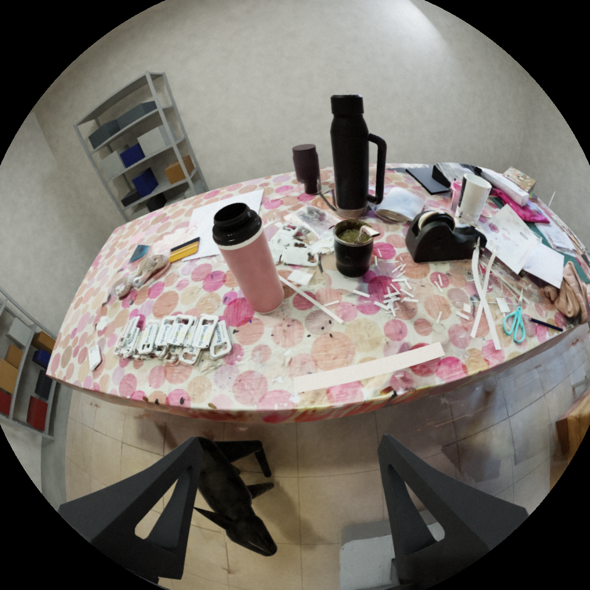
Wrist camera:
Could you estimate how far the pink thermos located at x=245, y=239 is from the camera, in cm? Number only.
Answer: 28.7
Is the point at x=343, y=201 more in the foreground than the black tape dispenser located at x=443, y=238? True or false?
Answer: False.
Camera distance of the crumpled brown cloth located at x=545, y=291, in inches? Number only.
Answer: 11.8
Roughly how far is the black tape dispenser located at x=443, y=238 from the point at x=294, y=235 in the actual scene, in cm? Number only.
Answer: 35.0
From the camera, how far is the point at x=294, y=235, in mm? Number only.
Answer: 539
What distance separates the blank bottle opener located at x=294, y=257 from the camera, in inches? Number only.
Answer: 19.4
